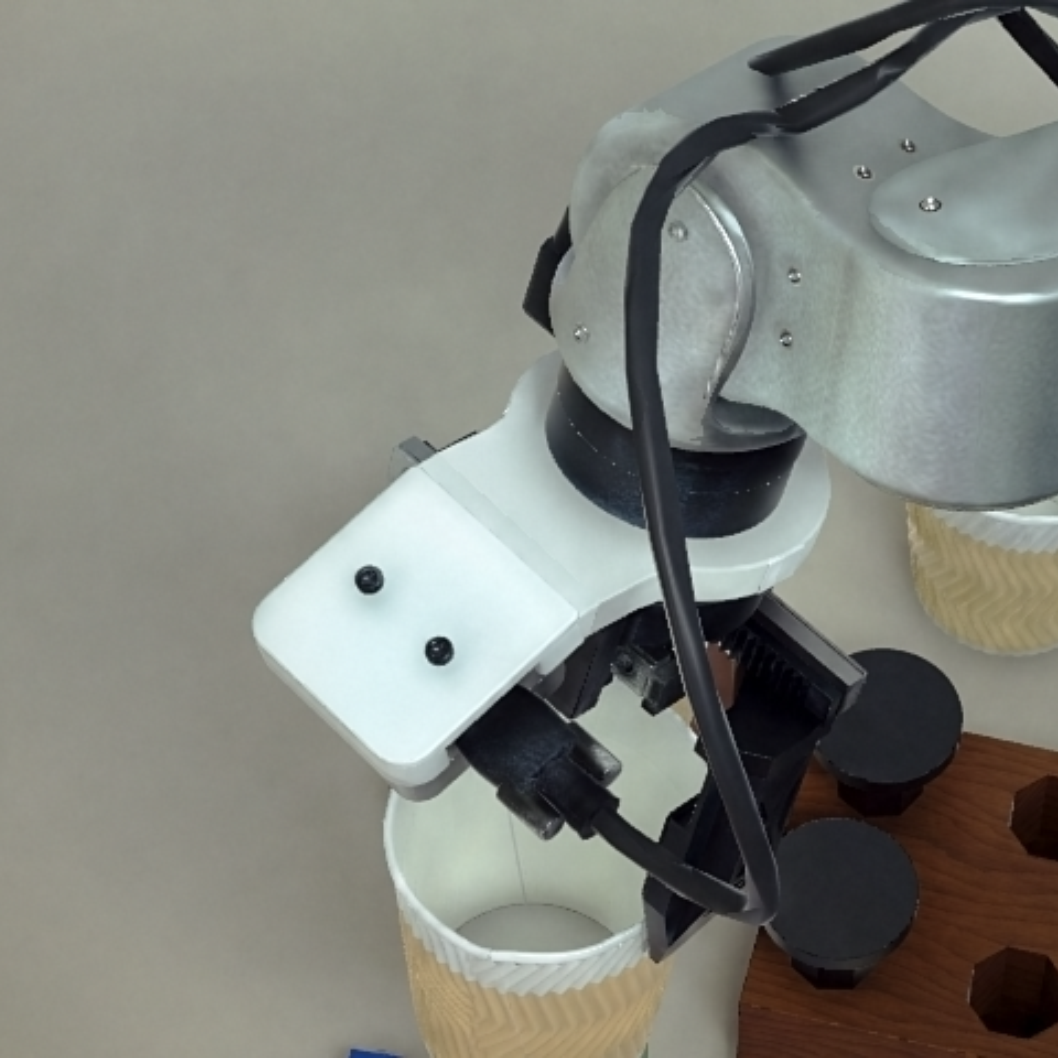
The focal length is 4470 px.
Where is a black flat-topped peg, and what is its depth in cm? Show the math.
Position in the image: (871, 893)
Opposite edges: (832, 989), (853, 820)
Size in the image = sqrt((853 - 832)**2 + (989 - 820)**2) = 170 px
Real size ~ 4.5 cm
Distance from the camera = focal length * real size / size in the image = 4470 * 4.5 / 170 = 118.3 cm
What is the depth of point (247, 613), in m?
1.238
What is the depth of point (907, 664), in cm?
114.6
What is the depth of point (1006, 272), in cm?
77.5
